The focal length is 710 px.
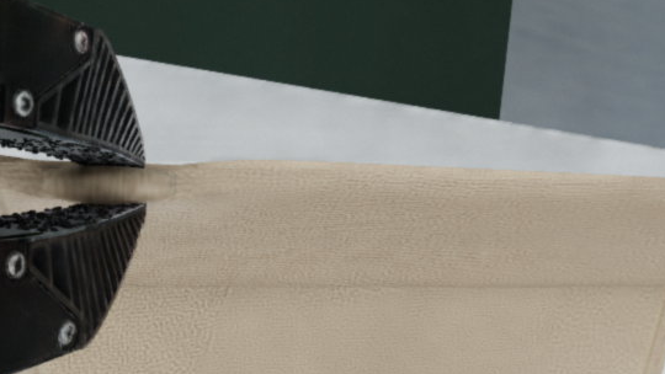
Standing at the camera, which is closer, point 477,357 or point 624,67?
point 477,357

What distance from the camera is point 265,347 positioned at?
32.4 centimetres

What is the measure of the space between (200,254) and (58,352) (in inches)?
4.91

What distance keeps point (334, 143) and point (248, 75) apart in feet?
1.564

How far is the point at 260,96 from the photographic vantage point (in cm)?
36.4

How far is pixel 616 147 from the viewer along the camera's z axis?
0.419m

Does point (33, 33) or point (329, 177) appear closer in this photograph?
point (33, 33)

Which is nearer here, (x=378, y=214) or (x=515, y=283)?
(x=378, y=214)

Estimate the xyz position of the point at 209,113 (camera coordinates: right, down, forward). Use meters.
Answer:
(-0.061, -0.037, 0.358)

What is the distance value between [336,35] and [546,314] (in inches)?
22.36

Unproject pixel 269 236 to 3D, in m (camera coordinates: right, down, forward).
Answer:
(-0.024, 0.019, 0.268)

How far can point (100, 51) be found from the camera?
164 millimetres

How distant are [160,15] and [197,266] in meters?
0.582

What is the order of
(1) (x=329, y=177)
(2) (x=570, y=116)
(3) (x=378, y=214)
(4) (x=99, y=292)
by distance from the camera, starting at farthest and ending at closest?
(2) (x=570, y=116)
(3) (x=378, y=214)
(1) (x=329, y=177)
(4) (x=99, y=292)

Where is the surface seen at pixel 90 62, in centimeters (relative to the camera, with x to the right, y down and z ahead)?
(-5.3, -2.8, 15.8)

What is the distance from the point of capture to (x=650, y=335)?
1.253 feet

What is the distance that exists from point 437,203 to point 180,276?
4.34 inches

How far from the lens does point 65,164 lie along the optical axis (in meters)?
0.202

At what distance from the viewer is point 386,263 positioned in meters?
0.303

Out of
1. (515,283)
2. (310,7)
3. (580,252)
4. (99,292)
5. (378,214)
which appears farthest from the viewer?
(310,7)

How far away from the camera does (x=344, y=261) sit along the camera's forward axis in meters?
0.296

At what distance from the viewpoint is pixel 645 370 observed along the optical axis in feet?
1.283

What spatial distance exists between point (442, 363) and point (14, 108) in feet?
0.881
